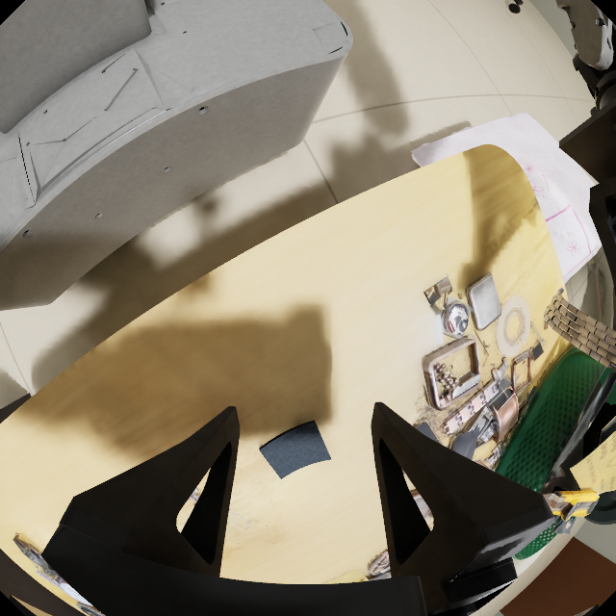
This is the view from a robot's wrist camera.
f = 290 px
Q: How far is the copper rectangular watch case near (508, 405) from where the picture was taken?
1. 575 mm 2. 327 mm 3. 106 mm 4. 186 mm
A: 4.
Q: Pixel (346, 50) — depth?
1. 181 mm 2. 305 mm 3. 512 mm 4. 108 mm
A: 1.
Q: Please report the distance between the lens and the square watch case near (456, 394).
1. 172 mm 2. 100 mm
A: 1.
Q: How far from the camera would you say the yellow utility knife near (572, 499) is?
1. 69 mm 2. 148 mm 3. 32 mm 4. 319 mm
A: 2.
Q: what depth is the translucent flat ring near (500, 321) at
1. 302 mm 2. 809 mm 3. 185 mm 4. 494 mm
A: 3.
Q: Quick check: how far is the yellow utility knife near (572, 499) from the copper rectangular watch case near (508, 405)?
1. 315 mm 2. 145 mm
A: 2.
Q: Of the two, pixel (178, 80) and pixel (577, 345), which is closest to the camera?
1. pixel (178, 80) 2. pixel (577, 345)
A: 2.
